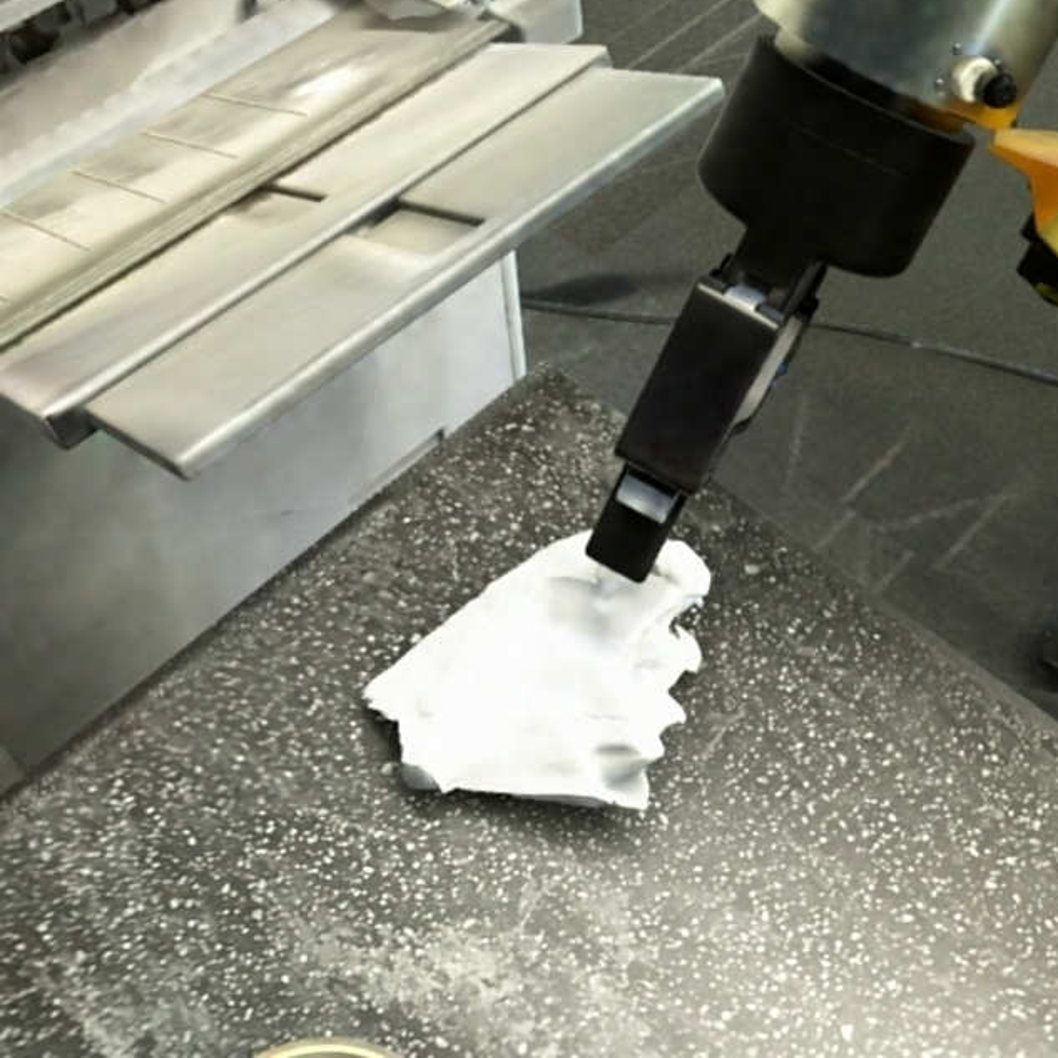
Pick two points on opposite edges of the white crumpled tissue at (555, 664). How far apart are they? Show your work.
Real size: about 9.6 cm
Edge pixels: (411, 649), (678, 677)
Size in pixels = sqrt((678 - 411)^2 + (677 - 649)^2) = 268 px
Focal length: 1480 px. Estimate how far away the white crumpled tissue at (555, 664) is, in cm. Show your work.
Depth = focal length * real size / size in pixels = 1480 * 9.6 / 268 = 53.0 cm
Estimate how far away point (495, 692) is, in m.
0.500
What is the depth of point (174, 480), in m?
1.004
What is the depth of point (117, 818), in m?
0.508
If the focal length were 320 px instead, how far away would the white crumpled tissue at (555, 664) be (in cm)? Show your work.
Depth = focal length * real size / size in pixels = 320 * 9.6 / 268 = 11.5 cm
